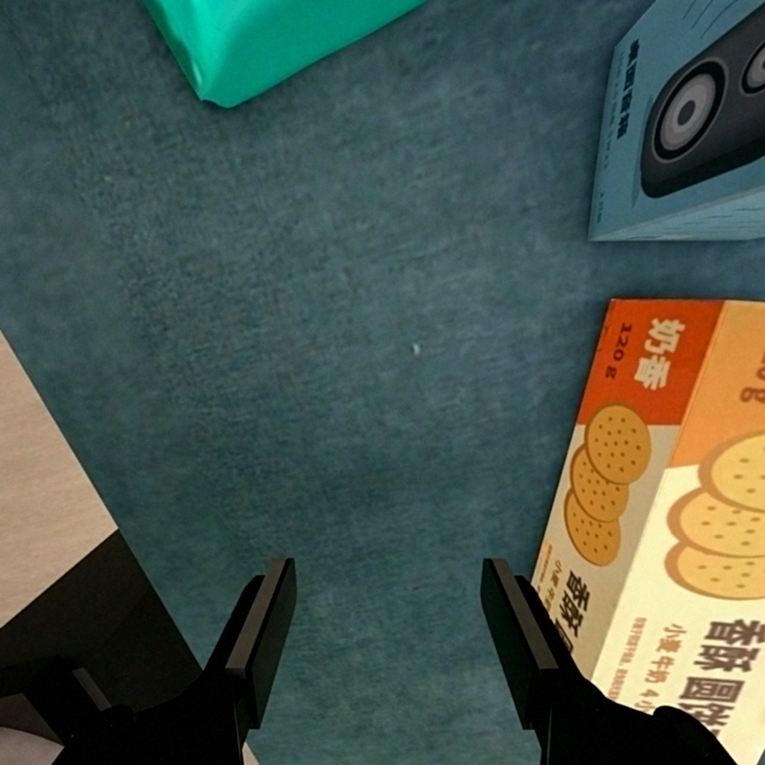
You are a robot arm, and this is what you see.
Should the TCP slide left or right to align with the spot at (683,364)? right
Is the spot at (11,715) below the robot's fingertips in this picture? Yes.
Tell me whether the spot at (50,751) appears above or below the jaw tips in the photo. In the photo, the spot at (50,751) is below the jaw tips.
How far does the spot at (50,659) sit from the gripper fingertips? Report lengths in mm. Estimated at 250 millimeters.
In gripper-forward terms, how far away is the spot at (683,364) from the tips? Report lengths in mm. 11 millimeters along the approach axis.
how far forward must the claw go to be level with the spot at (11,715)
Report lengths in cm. Roughly 3.5 centimeters.
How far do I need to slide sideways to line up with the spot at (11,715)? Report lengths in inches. 8.7 inches to the left, approximately.
